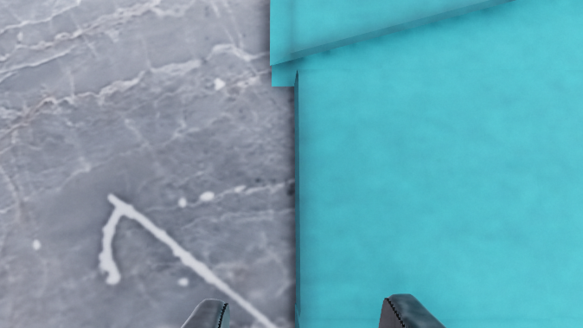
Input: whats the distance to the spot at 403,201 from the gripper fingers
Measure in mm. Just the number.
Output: 56
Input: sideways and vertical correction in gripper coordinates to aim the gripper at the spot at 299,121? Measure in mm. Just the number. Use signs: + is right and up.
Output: [1, 13]
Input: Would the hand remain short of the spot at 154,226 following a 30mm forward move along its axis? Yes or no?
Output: Yes
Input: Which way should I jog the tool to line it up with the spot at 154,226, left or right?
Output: left
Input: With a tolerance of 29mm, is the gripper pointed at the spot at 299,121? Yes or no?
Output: Yes
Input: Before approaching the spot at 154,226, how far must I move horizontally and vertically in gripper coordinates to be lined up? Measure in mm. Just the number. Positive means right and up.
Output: [-41, -13]
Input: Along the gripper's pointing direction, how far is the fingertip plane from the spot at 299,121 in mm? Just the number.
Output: 63
